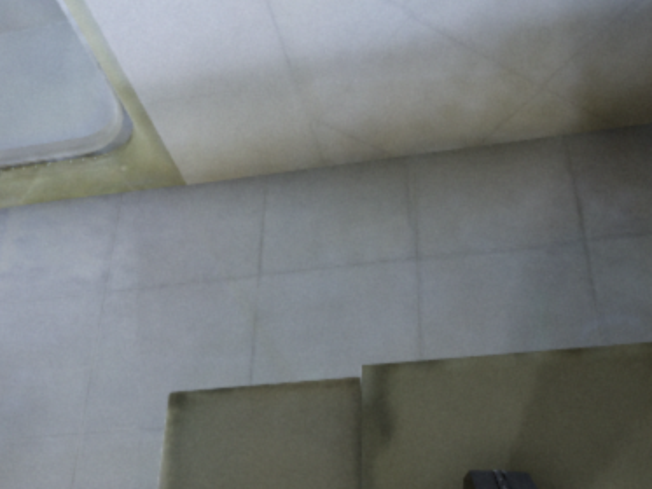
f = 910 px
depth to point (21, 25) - 738 mm
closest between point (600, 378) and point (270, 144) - Point (600, 378)
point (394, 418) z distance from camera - 189 mm
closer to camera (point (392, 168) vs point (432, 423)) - Point (432, 423)
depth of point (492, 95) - 602 mm
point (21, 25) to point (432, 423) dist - 647 mm
